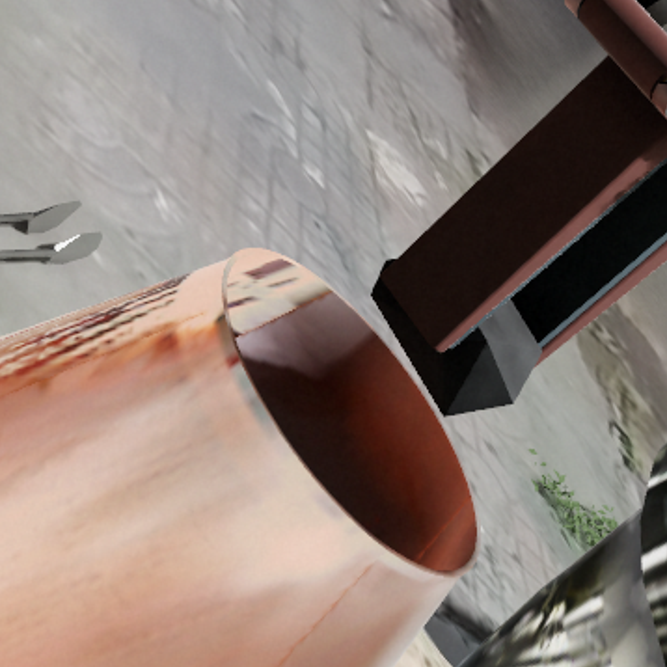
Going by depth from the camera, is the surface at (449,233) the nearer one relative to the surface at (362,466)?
Yes
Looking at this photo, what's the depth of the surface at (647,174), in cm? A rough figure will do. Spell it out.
Thirty-one centimetres
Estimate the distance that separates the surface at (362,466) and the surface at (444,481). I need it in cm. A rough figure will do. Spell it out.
Three centimetres
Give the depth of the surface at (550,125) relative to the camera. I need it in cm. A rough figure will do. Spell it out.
Thirty-two centimetres
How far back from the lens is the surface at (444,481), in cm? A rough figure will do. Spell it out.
Thirty-nine centimetres
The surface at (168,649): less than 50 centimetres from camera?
Yes
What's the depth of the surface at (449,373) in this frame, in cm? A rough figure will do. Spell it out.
Thirty-three centimetres
